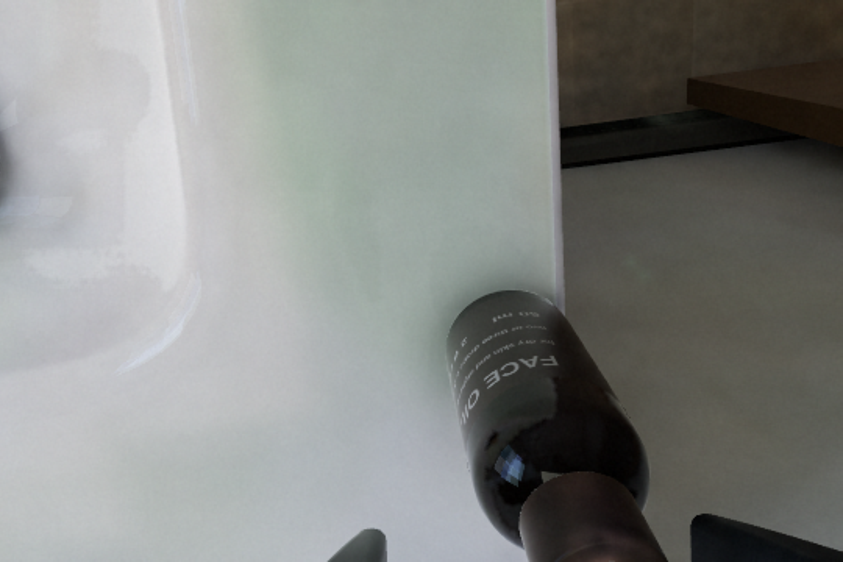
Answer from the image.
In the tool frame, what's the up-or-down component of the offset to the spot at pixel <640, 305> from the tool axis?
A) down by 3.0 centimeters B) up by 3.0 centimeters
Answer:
B
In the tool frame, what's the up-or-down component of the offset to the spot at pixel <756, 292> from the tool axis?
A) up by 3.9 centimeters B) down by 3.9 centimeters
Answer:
A
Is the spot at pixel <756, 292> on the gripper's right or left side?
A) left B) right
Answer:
B
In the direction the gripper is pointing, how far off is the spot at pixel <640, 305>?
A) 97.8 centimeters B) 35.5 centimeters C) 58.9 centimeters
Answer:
B
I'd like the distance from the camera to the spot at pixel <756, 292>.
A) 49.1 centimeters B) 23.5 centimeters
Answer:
A
